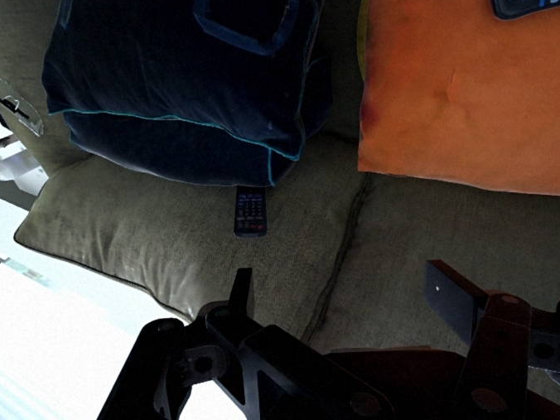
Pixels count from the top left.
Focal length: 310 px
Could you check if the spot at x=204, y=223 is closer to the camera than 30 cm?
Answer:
no
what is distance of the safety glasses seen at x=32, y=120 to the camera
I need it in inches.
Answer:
25.0
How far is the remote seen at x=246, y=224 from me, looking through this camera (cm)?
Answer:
45.2
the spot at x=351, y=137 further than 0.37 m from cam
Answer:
yes
